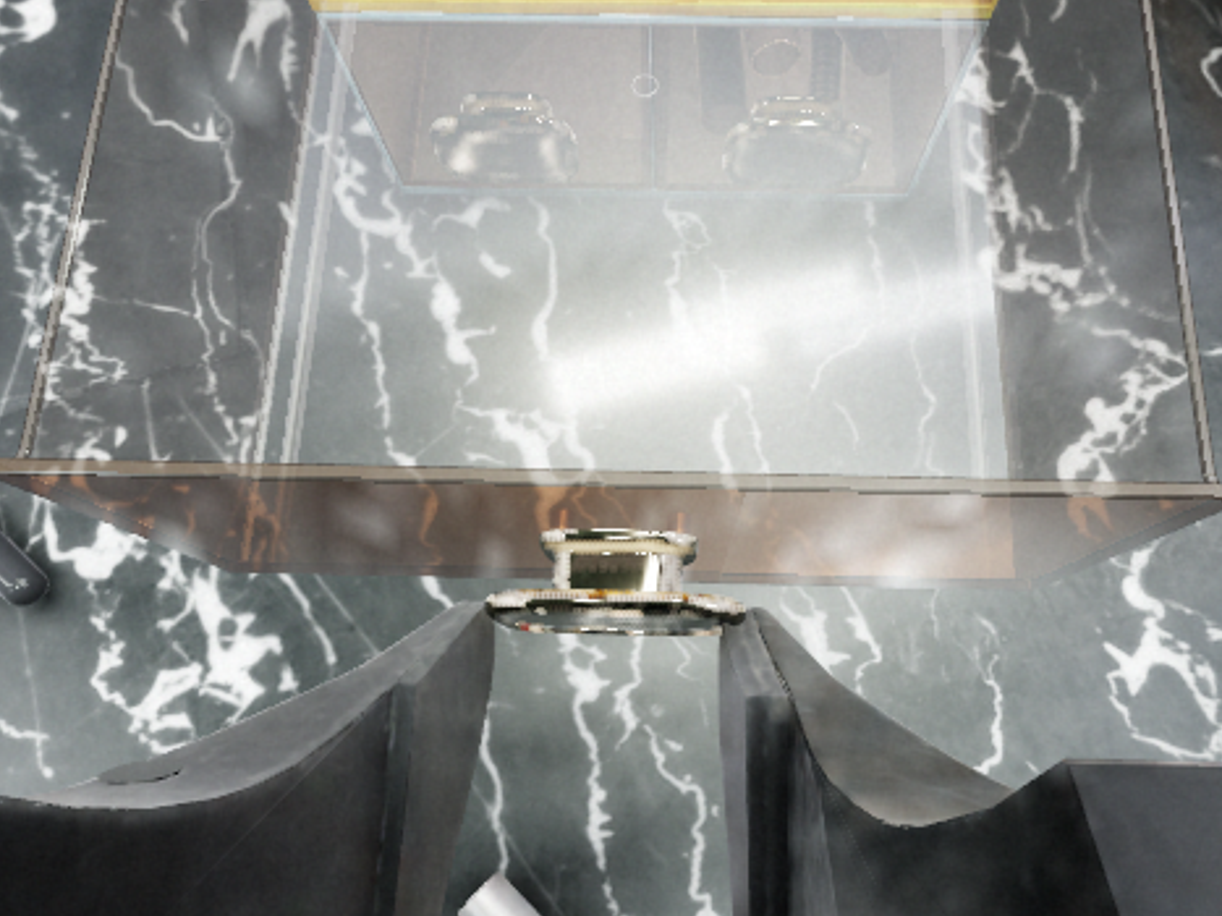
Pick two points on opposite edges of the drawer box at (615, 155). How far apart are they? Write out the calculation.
Physical size: about 16.3 cm
Opposite edges: (81, 155), (1172, 155)
Apparent size = 1172 - 81 = 1091 px
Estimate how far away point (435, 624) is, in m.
0.131
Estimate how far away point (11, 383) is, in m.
0.273
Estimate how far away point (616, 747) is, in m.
0.244
